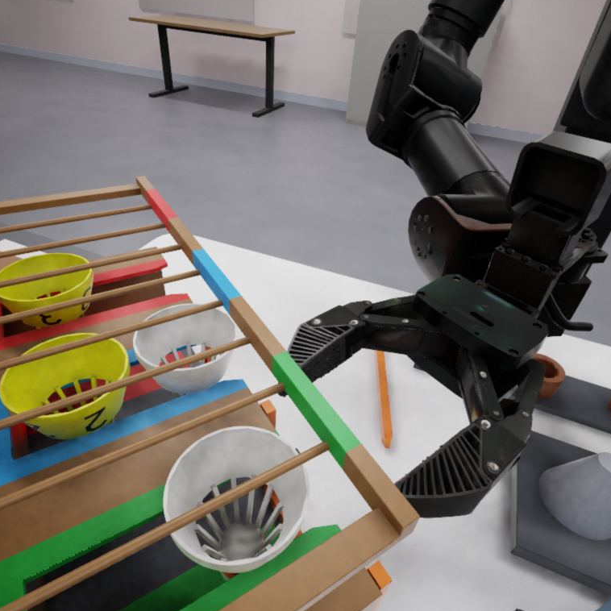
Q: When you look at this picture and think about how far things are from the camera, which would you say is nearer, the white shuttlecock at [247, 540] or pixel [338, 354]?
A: the white shuttlecock at [247, 540]
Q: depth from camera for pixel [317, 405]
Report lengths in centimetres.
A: 17.8 cm
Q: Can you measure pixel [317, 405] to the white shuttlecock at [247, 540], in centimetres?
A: 10.5 cm
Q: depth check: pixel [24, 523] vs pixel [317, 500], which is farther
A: pixel [317, 500]
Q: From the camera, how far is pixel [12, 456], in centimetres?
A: 22.6 cm
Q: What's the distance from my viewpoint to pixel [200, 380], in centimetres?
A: 25.7 cm
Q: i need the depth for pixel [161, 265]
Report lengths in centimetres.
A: 38.7 cm
